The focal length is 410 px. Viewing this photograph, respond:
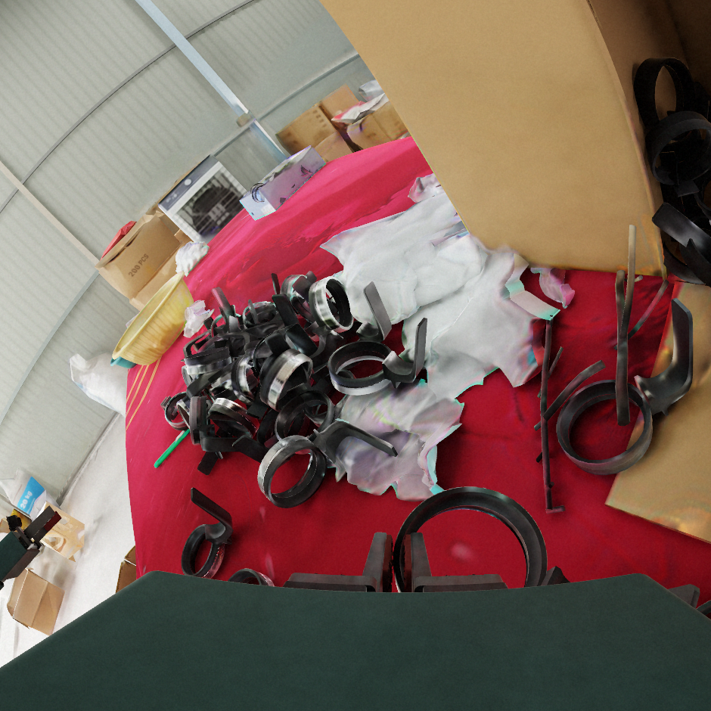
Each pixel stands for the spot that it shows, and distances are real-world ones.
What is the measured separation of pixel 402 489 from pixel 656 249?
31.7 cm

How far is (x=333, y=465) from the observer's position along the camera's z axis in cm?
40.9

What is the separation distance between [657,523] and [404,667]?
22.8 cm

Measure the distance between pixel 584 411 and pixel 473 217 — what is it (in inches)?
9.75

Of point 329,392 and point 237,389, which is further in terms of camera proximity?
point 237,389

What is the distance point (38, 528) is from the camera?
50.2 cm

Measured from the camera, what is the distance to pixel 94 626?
0.063 meters

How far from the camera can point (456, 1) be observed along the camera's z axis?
0.228 meters

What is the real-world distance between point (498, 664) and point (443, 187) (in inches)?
17.21

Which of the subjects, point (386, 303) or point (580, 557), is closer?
point (580, 557)

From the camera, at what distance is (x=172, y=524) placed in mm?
554

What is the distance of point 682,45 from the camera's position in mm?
325

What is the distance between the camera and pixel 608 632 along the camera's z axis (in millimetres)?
58

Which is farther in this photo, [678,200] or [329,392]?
[329,392]

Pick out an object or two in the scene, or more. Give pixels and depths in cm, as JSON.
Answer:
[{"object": "white plastic bag", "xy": [470, 322], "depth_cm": 38.7}]

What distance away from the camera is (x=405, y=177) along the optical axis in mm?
912

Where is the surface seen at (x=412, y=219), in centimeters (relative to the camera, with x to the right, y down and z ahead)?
(7.8, -19.6, 56.9)

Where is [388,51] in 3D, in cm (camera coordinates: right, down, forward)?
(2.0, -27.8, 30.7)
